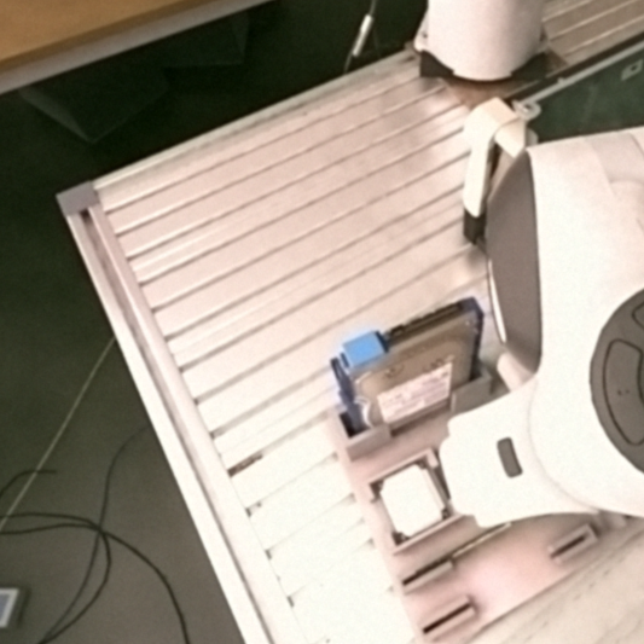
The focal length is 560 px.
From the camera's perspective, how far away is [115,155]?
6.699 feet

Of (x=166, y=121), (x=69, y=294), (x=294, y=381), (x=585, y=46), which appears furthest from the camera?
(x=166, y=121)

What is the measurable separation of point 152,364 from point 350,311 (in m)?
0.20

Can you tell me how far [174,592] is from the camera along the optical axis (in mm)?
1327

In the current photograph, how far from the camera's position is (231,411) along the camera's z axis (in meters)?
0.56

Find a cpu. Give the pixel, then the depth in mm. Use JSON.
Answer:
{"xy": [413, 502], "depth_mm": 472}

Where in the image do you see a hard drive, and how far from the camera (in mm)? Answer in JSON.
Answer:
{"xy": [372, 388], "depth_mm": 413}

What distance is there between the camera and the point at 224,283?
63.6 cm

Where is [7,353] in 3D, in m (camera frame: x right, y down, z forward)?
(-0.816, 0.077, 1.709)

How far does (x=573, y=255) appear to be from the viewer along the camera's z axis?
20.5 cm

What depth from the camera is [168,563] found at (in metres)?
1.36

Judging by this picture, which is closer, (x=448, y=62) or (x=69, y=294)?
(x=448, y=62)

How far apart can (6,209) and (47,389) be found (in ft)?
2.29

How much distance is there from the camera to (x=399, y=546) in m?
0.46

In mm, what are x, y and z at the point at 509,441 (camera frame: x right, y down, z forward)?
(106, 67, 306)

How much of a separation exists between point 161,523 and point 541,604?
1.13m

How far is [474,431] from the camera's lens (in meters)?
0.32

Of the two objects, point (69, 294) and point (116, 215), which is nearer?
point (116, 215)

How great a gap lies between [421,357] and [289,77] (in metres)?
1.97
